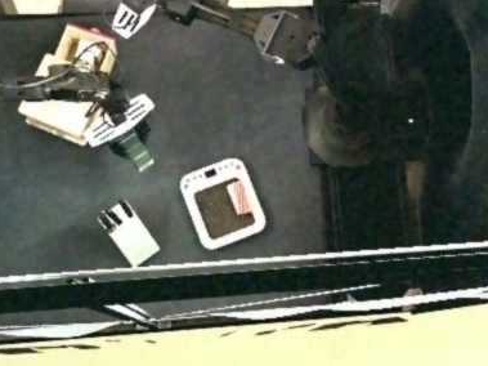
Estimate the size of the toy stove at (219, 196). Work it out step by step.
Physical size ~ 18.3 cm
Endpoints: (208, 166), (236, 239)
Size in pixels = sqrt((236 - 208)**2 + (239 - 166)**2) = 78 px
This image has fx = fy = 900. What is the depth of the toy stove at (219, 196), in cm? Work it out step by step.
Depth = focal length * physical size / size in pixels = 900 * 18.3 / 78 = 211.2 cm
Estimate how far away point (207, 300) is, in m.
2.044
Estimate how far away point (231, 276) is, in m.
0.782
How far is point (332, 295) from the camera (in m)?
2.071
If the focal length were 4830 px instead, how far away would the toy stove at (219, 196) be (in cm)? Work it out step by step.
Depth = focal length * physical size / size in pixels = 4830 * 18.3 / 78 = 1133.2 cm
